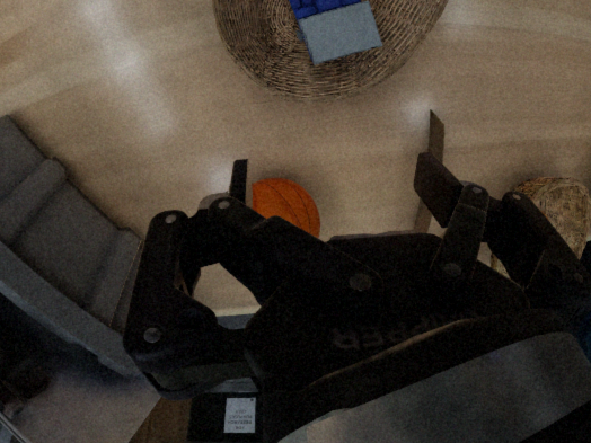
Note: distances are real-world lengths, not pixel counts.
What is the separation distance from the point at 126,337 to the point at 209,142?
0.834 feet

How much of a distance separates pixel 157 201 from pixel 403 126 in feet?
0.886

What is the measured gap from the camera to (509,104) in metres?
0.286

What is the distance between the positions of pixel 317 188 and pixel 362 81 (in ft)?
0.443

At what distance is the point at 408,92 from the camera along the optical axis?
10.90 inches

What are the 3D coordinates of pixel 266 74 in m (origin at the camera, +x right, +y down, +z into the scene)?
(-0.020, -0.108, 0.219)

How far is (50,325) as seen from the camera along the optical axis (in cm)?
19.0

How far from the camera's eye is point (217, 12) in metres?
0.175

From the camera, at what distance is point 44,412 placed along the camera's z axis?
0.150 metres

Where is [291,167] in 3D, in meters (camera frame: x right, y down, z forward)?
(-0.004, -0.054, 0.316)

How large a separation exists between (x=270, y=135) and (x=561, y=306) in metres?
0.267

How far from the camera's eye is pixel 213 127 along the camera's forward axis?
0.932 ft

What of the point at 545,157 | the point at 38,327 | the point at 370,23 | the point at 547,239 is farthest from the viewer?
the point at 545,157

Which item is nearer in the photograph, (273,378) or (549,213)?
(273,378)

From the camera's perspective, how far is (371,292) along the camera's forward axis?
72 millimetres

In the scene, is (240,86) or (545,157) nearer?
(240,86)

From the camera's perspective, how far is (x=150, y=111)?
0.875 ft
